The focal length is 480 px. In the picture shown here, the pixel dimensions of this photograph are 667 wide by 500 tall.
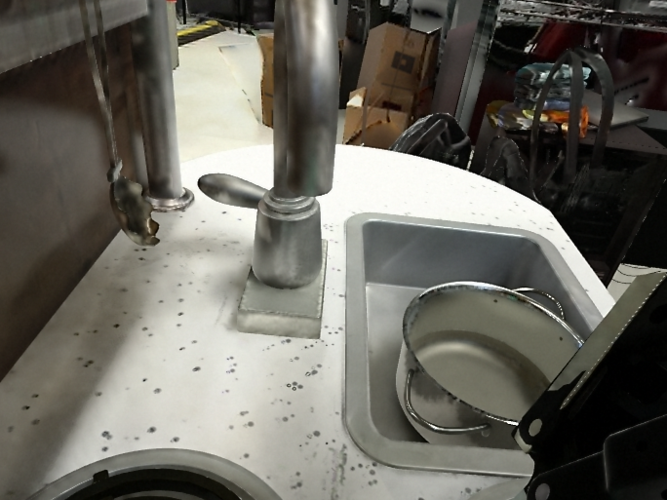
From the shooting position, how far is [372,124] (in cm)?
181.4

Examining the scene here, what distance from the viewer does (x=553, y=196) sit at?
123.3cm

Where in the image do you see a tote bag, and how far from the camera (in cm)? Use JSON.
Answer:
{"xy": [510, 165], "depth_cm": 103.2}

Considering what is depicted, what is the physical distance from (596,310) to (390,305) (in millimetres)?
164

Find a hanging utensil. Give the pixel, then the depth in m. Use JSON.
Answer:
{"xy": [129, 207], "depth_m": 0.253}

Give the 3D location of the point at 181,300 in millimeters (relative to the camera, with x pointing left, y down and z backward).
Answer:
(98, 33, -310)

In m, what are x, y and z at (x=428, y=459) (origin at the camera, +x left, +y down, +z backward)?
(-0.046, 0.101, -0.227)

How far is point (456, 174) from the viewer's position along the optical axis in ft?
1.758

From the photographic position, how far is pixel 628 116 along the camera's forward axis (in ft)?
4.248

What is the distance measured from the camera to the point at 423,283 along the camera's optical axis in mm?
451

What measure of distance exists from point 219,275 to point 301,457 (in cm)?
15.3

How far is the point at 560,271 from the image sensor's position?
0.384 metres

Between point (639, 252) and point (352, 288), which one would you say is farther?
point (639, 252)

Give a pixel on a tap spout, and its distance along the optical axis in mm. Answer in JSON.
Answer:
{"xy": [319, 55], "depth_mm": 168}

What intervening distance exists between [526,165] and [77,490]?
1.205m

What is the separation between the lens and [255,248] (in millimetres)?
299

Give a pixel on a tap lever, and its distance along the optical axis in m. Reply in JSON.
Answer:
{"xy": [227, 195], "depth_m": 0.330}

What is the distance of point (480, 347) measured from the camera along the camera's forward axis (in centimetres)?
38.8

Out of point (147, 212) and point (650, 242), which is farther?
point (650, 242)

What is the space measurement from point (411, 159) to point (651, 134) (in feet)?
3.626

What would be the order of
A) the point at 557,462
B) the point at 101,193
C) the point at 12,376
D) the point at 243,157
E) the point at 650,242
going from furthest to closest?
the point at 650,242 → the point at 243,157 → the point at 101,193 → the point at 12,376 → the point at 557,462
